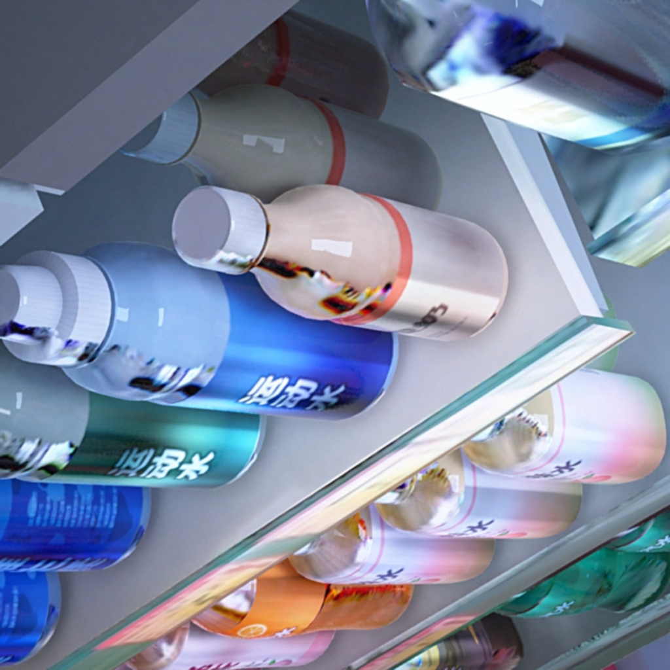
Would a ruler show the yoghurt drink bottle seen at (x=457, y=281) as wider than 9cm? Return a boolean. -> False
Please tell me the depth of the yoghurt drink bottle seen at (x=457, y=281) as seen from the camera. Give it in cm. No need to be exact. -> The z-distance from the camera to the yoghurt drink bottle seen at (x=457, y=281) is 84cm.
